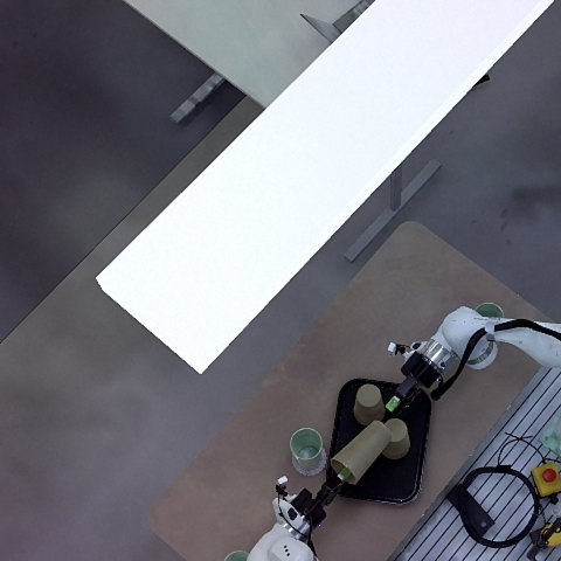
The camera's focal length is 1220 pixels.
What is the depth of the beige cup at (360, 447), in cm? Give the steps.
True size ≈ 7.5 cm
Endpoints: (353, 440), (373, 461)
Size in pixels = √((373 - 353)² + (461 - 440)²) = 29 px
Distance = focal length × true size / size in pixels = 1220 × 7.5 / 29 = 315.5 cm
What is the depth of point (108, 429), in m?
4.396
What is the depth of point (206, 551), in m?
3.346
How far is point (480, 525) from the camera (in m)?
3.496
